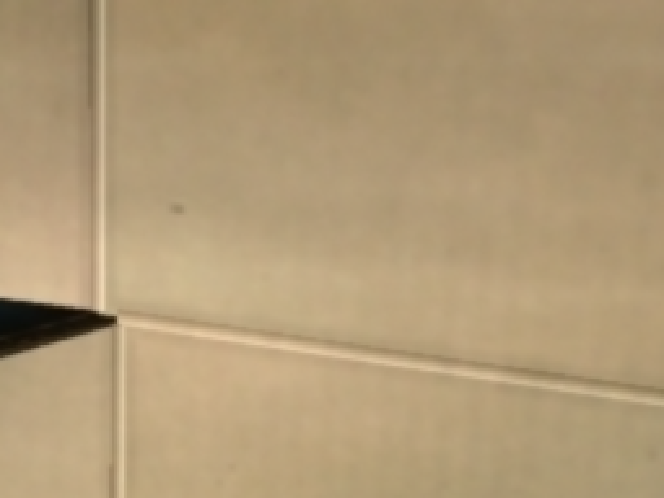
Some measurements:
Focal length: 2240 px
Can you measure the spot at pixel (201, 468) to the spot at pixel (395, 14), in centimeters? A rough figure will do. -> 6 centimeters
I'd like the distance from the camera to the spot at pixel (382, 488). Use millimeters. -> 275 millimeters
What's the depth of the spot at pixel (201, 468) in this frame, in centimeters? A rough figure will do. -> 28 centimeters
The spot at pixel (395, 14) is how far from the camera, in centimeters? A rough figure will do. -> 26 centimeters
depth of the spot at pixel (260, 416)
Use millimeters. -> 277 millimeters
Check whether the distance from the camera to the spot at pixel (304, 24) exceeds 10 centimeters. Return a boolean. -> True
